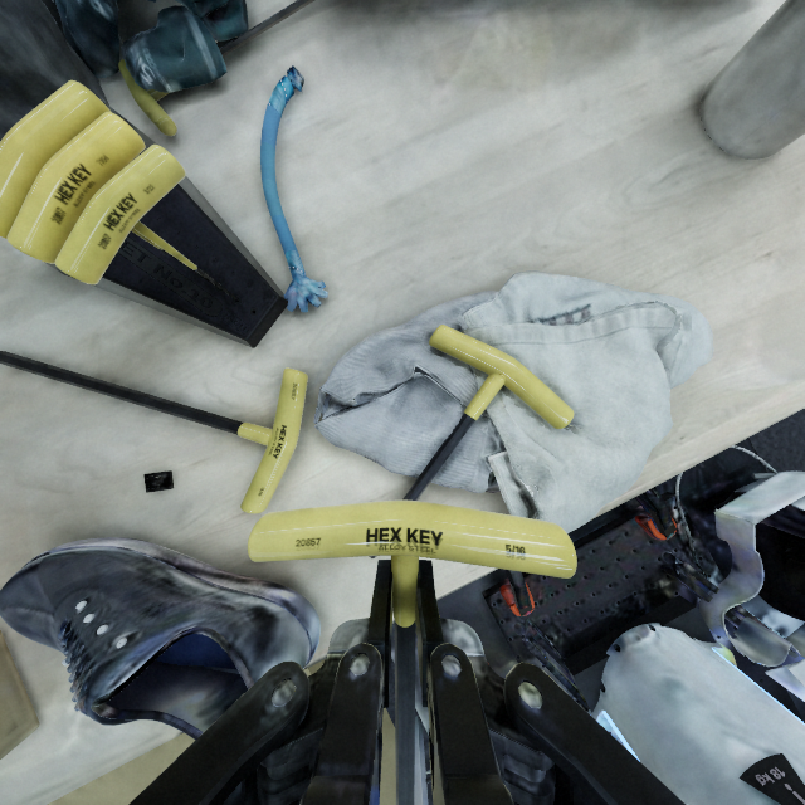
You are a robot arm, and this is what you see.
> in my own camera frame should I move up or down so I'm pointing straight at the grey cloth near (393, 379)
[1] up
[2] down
1
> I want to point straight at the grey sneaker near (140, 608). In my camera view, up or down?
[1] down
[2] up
1
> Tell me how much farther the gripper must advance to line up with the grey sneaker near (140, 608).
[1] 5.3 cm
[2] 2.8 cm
1
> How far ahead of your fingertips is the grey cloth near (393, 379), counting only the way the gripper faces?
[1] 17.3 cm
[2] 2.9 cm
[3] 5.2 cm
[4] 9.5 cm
4
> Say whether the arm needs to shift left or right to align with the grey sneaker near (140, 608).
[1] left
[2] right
1
